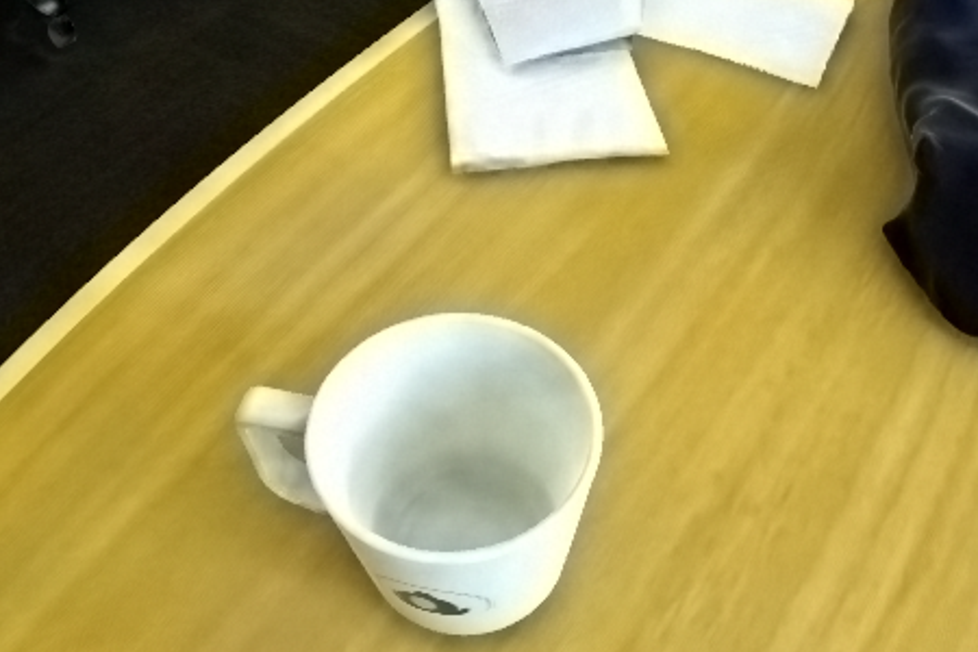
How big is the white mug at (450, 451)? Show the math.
True span ≈ 10.2 cm
Opposite edges: (348, 352), (565, 562)
Span in pixels = √((565 − 348)² + (562 − 352)²) = 302 px
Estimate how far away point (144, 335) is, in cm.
44.0
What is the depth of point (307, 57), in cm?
175.8
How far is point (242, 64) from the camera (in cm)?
175.3
